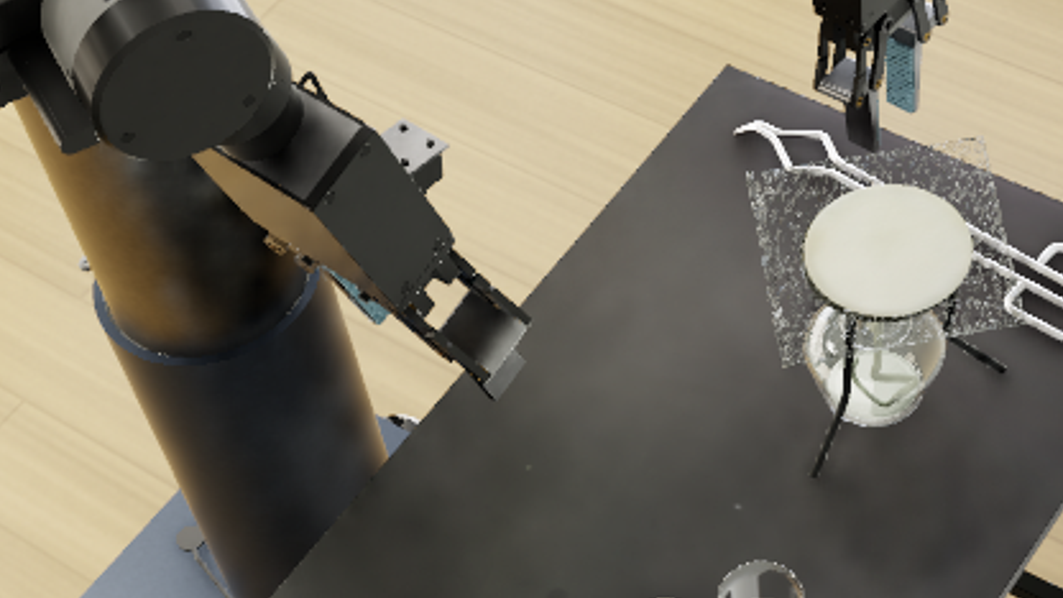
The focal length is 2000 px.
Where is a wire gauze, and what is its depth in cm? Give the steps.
Location: (895, 254)
Edges: (807, 271), (968, 226)
Apparent span = √((968 − 807)² + (271 − 226)²) = 167 px
True span ≈ 10.3 cm
Depth = focal length × true span ÷ apparent span = 2000 × 10.3 ÷ 167 = 123.4 cm
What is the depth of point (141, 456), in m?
2.340
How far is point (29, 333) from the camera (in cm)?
246.3
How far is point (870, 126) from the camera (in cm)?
137.4
